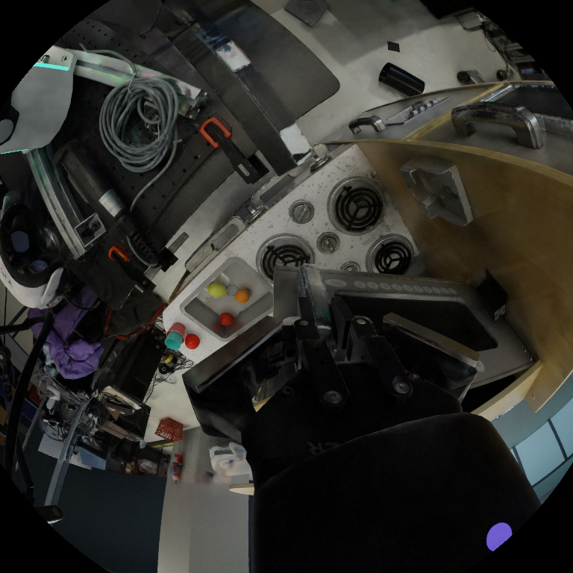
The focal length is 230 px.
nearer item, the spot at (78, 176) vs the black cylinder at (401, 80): The spot at (78, 176).
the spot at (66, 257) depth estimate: 292 mm.
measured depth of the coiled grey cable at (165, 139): 204 mm.
